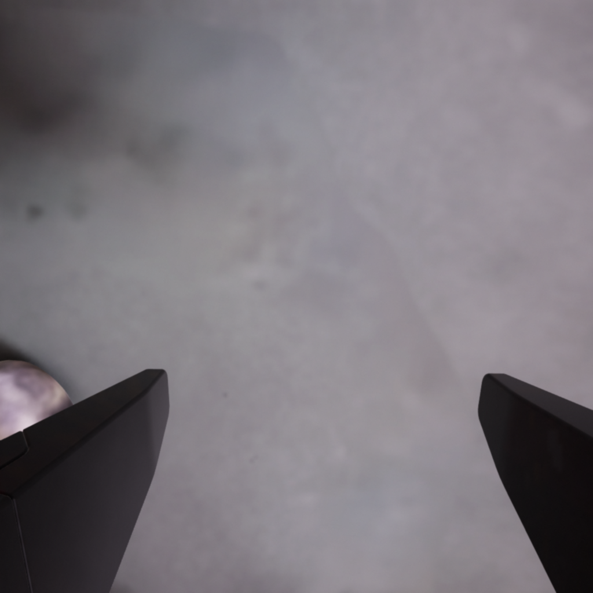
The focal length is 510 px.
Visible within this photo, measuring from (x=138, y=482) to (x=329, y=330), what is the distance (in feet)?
0.351

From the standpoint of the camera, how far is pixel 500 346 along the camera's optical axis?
0.607 ft

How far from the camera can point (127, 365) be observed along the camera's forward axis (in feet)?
0.626

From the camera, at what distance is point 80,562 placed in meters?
0.071

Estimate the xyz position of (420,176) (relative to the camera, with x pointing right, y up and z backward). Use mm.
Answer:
(44, 42, -179)

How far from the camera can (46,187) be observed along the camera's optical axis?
18.4 cm

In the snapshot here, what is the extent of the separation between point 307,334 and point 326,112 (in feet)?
0.258

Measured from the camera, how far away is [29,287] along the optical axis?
0.619 feet

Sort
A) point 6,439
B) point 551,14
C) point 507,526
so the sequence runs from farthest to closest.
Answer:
point 507,526, point 551,14, point 6,439

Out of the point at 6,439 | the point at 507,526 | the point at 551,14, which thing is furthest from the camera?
the point at 507,526

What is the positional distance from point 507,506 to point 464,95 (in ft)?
0.494

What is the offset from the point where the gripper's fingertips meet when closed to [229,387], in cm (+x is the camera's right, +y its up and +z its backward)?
(-3.1, -1.3, -8.2)

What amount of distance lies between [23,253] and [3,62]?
0.067 meters

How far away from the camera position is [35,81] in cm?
18.0

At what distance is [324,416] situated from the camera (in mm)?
190

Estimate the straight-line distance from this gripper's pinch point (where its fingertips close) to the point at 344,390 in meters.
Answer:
0.082

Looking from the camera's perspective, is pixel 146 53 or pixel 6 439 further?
pixel 146 53

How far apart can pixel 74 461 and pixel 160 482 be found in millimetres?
139

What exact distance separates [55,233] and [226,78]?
0.273 feet

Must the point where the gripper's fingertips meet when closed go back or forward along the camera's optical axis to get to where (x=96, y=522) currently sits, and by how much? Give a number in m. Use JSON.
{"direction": "back", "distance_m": 0.034}

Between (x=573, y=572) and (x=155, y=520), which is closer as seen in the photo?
(x=573, y=572)

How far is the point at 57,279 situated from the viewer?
0.617 ft

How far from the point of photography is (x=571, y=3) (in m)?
0.171

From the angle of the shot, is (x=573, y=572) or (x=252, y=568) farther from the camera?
(x=252, y=568)

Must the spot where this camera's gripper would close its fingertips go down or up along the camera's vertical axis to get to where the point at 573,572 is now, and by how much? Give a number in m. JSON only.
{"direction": "down", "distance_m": 0.021}

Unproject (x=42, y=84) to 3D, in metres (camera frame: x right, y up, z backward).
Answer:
(-0.090, 0.075, -0.180)

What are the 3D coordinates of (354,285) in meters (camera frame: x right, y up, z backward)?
(0.021, 0.004, -0.184)
